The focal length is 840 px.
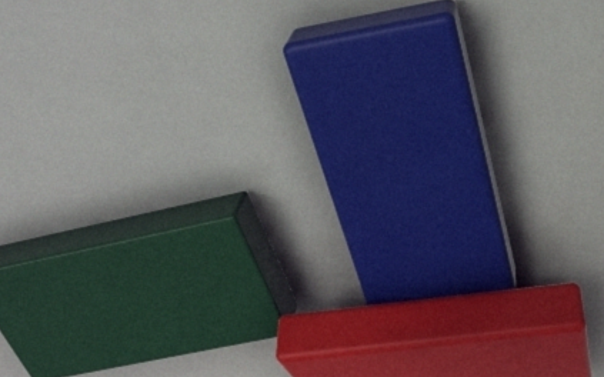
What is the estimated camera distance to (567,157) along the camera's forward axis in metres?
0.109

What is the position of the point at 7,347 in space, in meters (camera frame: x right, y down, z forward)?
(-0.046, 0.026, 0.147)

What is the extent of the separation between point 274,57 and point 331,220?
0.026 m

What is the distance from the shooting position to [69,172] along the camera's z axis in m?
0.126

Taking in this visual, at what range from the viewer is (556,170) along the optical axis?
0.111 m

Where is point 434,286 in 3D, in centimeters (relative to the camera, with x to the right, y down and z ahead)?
(1.8, 1.3, 11.5)

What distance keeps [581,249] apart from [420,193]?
2.8 cm

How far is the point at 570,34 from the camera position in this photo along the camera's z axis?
10.1 centimetres

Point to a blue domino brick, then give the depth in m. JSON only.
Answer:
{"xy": [360, 100], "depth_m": 0.102}

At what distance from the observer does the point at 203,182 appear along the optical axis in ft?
0.403

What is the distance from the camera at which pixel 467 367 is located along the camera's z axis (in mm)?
116

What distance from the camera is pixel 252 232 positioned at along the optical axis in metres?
0.119

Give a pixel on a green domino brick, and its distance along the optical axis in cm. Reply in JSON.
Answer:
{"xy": [37, 286], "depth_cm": 12.8}

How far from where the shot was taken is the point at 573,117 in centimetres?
10.6

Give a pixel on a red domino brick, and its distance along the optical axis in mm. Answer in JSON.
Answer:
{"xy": [523, 333], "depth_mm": 107}
